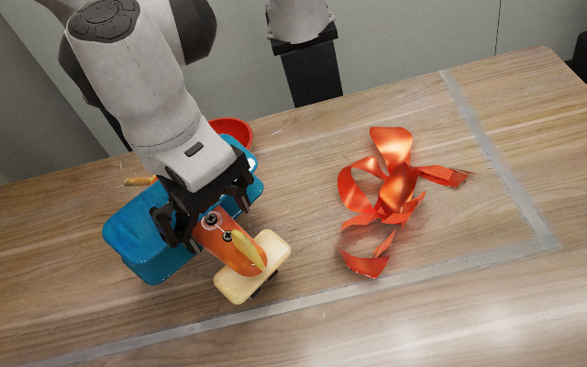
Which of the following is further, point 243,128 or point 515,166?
point 243,128

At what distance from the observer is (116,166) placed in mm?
996

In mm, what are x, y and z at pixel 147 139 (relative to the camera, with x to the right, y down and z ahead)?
(-154, -47, 474)

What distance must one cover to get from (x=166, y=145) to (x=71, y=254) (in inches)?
19.28

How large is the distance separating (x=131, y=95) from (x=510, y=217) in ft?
1.840

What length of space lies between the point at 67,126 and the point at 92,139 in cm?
17.1

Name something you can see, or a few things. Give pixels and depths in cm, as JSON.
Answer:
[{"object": "red ribbon", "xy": [394, 210], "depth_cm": 72.7}]

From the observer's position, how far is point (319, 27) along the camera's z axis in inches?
44.63

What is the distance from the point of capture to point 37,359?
70.6 cm

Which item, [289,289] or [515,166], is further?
[515,166]

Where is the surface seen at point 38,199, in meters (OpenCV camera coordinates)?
(-0.555, 0.035, 0.981)

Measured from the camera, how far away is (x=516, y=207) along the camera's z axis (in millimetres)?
690

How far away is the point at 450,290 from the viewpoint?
625 millimetres

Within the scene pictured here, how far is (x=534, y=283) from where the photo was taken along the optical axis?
0.605 meters

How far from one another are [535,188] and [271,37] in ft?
2.459

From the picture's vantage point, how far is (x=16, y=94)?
1.564 meters

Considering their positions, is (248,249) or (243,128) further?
(243,128)

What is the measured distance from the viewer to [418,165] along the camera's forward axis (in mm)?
794
